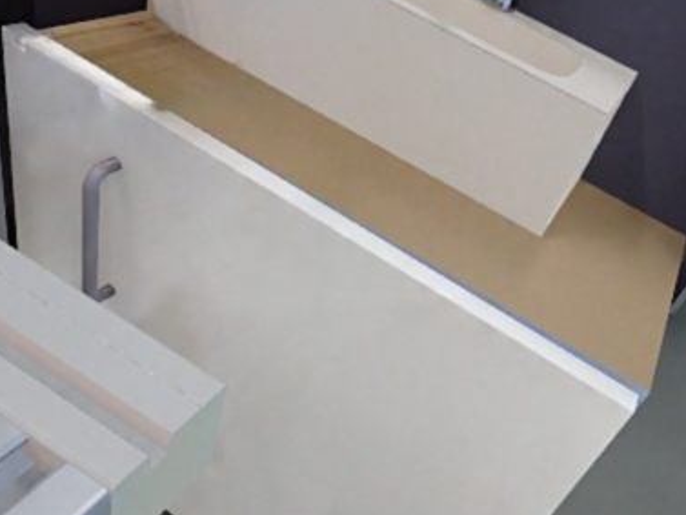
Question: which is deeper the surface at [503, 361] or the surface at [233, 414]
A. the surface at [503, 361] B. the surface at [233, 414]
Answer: B. the surface at [233, 414]

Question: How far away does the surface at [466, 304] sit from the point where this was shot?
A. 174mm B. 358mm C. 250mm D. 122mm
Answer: B. 358mm

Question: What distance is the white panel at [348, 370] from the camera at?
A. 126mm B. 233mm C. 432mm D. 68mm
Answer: C. 432mm

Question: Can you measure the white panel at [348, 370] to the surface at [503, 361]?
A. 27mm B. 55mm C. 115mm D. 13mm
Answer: C. 115mm

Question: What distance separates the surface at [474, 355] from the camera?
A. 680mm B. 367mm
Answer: B. 367mm

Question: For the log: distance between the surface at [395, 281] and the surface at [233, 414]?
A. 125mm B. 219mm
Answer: B. 219mm

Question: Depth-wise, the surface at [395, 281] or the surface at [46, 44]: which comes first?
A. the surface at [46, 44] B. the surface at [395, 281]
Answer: B. the surface at [395, 281]

